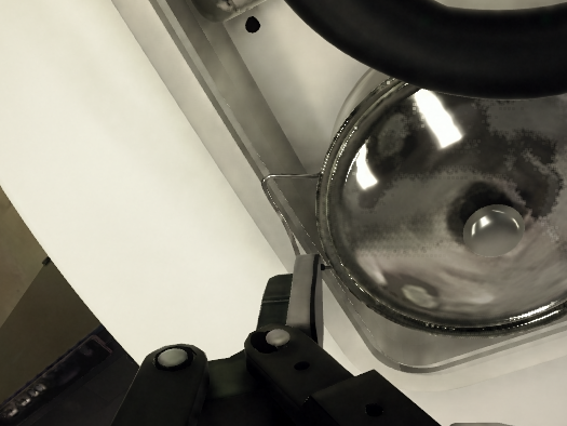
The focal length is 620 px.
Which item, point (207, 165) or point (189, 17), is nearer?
point (189, 17)

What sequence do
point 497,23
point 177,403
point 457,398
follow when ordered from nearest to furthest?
point 497,23
point 177,403
point 457,398

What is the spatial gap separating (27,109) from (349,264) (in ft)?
0.406

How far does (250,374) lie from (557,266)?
0.110 meters

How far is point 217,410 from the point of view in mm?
109

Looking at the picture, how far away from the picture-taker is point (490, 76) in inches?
3.15

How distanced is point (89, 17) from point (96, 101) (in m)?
0.028

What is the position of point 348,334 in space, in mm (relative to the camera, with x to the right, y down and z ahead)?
(24, 45, 229)

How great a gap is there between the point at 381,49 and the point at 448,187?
0.094m

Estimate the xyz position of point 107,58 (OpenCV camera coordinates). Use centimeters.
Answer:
(-5.8, -5.1, 20.6)

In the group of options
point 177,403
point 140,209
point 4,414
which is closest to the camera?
point 177,403

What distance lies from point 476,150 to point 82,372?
0.506m

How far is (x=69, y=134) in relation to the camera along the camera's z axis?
221 millimetres

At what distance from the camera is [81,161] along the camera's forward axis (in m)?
0.226

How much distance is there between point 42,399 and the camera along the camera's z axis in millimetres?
599

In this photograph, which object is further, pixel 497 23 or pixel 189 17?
pixel 189 17

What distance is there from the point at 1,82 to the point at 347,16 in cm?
17.1

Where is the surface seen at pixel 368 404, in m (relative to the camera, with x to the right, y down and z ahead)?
(0.012, 0.028, 0.090)

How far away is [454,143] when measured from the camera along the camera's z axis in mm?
162

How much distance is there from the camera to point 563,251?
6.96 inches

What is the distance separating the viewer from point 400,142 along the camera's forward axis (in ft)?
0.542

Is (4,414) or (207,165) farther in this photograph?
(4,414)

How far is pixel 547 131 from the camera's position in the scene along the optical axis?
15.9 cm
